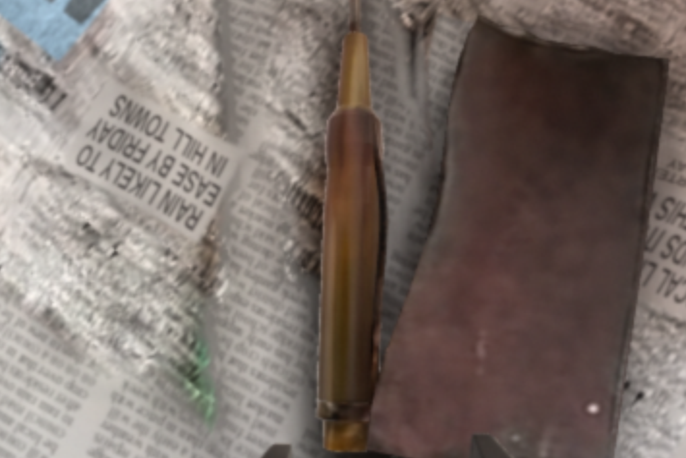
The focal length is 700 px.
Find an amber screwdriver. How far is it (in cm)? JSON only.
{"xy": [350, 399], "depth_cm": 14.4}
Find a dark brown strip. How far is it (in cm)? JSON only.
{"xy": [474, 350], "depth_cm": 14.7}
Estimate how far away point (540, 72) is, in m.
0.161
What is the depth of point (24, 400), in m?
0.156
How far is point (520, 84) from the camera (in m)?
0.160
